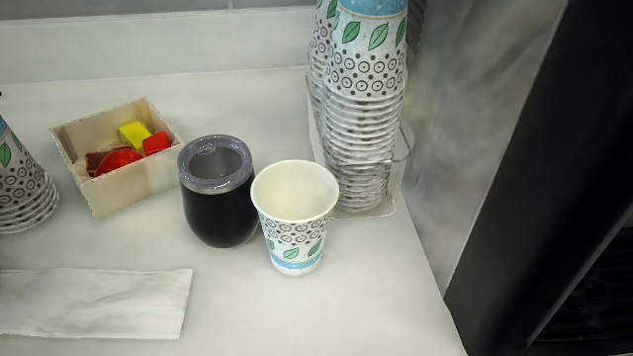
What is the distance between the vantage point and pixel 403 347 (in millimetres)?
459

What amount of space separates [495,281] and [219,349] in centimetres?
27.2

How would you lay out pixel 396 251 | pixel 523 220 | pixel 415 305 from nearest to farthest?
1. pixel 523 220
2. pixel 415 305
3. pixel 396 251

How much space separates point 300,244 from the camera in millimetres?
462

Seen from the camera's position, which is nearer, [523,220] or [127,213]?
[523,220]

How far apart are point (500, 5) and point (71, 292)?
0.500 m

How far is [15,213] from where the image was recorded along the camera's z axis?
530mm

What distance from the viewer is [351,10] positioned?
40.8 centimetres

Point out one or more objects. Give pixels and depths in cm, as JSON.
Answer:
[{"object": "black tumbler", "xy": [221, 228], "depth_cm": 48.9}, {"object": "stacked paper cup", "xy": [368, 27], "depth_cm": 41.0}, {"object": "single paper cup", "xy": [292, 212], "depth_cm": 53.1}, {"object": "light wooden box", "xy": [101, 134], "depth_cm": 64.2}, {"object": "white paper napkin", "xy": [87, 308], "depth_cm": 47.9}]

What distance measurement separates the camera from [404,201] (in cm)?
60.4

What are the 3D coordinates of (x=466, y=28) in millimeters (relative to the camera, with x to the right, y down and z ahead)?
(130, -130, 392)

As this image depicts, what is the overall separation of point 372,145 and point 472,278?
0.175m

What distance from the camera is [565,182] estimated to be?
285mm

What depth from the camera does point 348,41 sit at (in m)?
0.426

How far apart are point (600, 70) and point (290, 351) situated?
360 mm

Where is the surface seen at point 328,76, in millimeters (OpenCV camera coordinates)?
(13, -105, 468)

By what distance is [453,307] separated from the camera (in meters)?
0.476

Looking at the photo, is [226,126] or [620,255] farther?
[226,126]
